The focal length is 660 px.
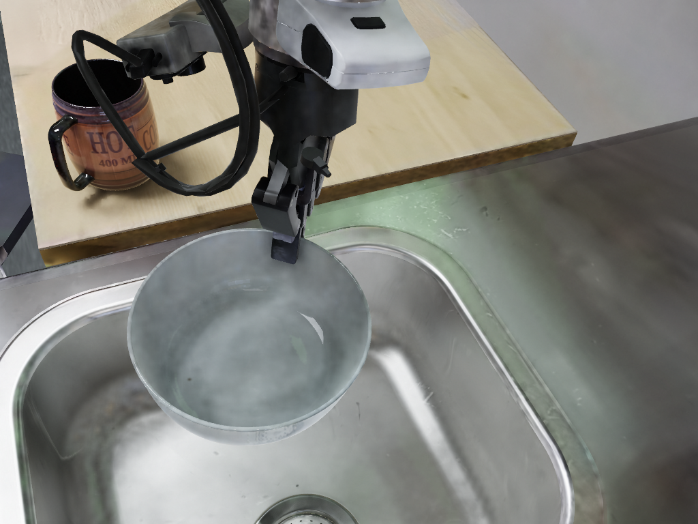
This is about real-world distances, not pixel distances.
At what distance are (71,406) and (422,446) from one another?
362 millimetres

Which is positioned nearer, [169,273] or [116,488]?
[169,273]

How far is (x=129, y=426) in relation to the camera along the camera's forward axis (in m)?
0.69

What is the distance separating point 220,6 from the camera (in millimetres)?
250

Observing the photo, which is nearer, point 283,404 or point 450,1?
point 283,404

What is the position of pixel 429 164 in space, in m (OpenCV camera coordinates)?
(0.096, -0.115, 0.779)

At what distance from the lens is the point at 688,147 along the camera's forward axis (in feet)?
2.81

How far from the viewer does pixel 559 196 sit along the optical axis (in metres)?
0.77

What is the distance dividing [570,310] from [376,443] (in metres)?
0.25

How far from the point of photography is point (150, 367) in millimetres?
494

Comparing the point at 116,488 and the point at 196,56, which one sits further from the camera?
the point at 116,488

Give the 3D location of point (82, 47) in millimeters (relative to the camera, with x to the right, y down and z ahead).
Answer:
(-127, -103, 315)

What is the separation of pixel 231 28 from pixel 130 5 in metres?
0.78

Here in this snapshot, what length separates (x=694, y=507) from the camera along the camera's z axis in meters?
0.54

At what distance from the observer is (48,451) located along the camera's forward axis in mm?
590

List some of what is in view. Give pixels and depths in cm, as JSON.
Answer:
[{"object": "bowl", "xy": [191, 346], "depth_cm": 53.0}]

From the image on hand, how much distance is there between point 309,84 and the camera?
42.0cm

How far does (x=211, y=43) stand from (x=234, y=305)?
226 millimetres
